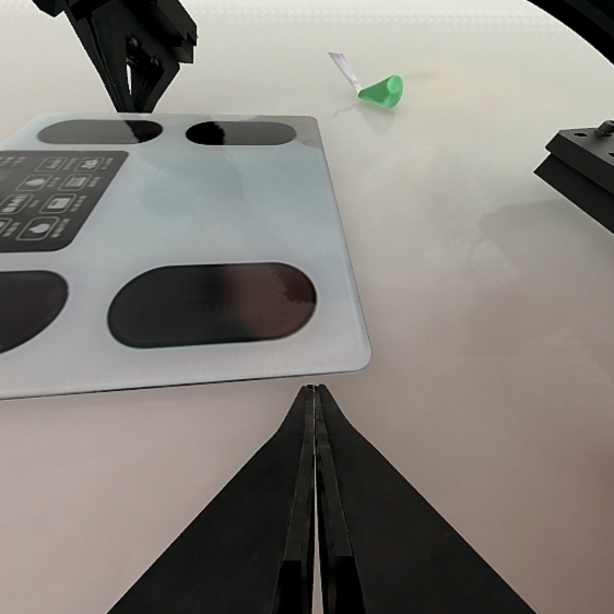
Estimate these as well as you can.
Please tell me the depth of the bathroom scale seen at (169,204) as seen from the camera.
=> 0.14 meters.
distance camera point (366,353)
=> 0.09 meters.
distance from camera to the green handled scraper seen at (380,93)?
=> 0.26 meters.
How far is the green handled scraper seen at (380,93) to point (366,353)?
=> 0.35 meters.
